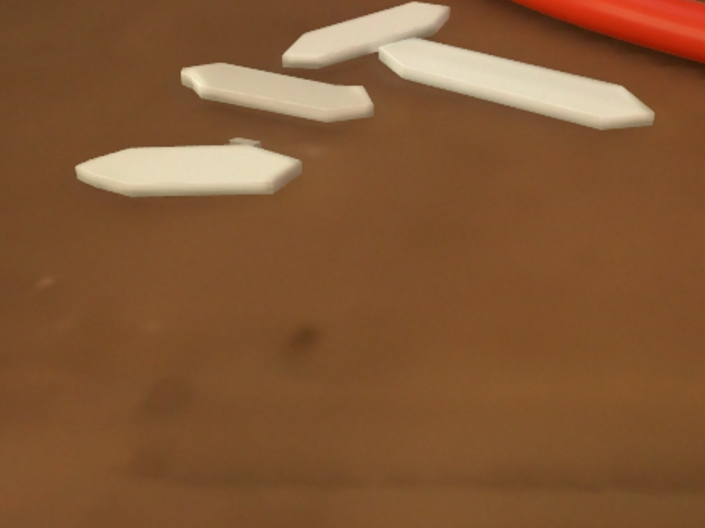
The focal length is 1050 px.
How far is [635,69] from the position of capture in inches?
8.37

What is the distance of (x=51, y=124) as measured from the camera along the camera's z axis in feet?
0.66

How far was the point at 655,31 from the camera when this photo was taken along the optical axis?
0.21 m

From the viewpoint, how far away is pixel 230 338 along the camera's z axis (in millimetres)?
155

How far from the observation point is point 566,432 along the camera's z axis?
14.0 centimetres

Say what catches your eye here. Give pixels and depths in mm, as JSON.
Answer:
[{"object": "pointed white offcut", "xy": [555, 97], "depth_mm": 199}]

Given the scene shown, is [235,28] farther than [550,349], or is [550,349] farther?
[235,28]

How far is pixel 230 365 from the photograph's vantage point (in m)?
0.15

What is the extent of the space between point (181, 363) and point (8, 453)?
27 millimetres

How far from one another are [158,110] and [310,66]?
3.2cm

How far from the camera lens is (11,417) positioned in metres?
0.14

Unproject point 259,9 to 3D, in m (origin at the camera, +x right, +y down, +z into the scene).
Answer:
(-0.020, -0.056, 0.235)

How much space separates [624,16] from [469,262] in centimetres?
7.6

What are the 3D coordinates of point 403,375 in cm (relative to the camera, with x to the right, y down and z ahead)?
(0.7, 1.6, 14.9)

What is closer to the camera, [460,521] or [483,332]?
[460,521]

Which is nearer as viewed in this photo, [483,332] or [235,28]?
[483,332]

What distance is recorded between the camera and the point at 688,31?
0.21 m

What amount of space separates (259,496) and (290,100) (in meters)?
0.09
